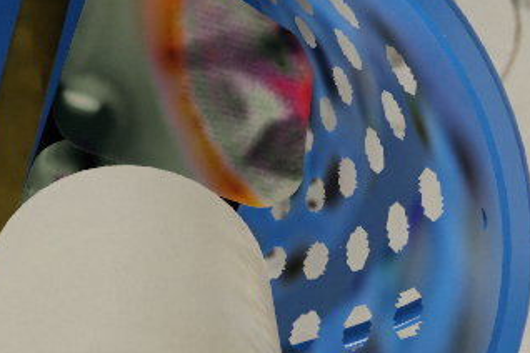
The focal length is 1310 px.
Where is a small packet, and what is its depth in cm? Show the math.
Position in the image: (172, 110)
Endpoints: (75, 29), (309, 108)
Span in the image = √((309 − 75)² + (108 − 29)²) = 247 px
True span ≈ 4.9 cm
Depth = focal length × true span / span in the image = 1310 × 4.9 / 247 = 26.0 cm
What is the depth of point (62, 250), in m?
0.16
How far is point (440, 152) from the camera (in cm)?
21.5
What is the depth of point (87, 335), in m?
0.14
